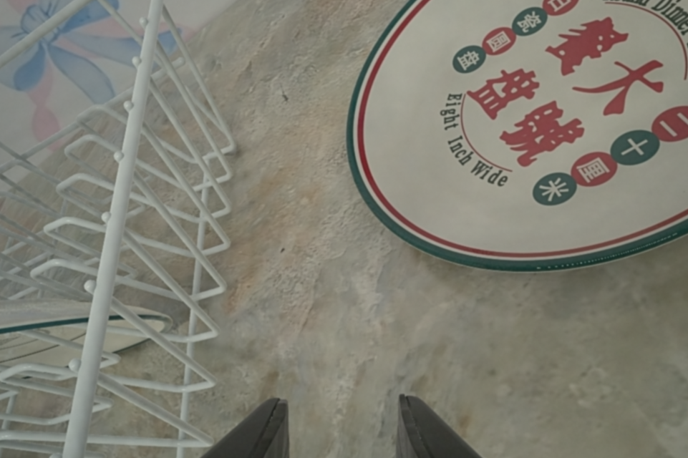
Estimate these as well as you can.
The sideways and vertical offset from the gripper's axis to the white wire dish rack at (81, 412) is 2.7 in left and 0.8 in down.
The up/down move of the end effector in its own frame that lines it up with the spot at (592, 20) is 3.4 in up.
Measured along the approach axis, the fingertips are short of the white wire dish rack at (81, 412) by 1.3 in.
